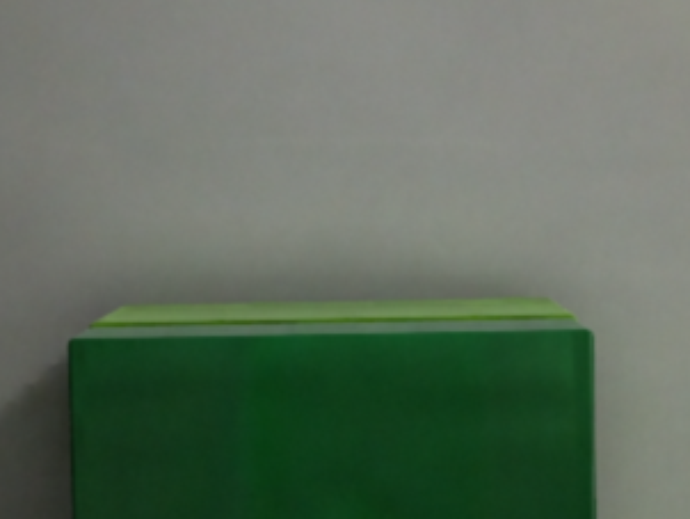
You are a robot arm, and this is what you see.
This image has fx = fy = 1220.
How far from the camera would you say pixel [368, 446] is? 14 centimetres
So how far is the light green block @ [544, 307] from pixel [161, 250]? 5 centimetres
Depth estimate for the light green block @ [544, 307], please. 15 centimetres
Along the viewing direction, how far away is pixel [161, 250]? 17 centimetres
By what amount is pixel [432, 156] deeper than pixel [236, 492]? 3 centimetres
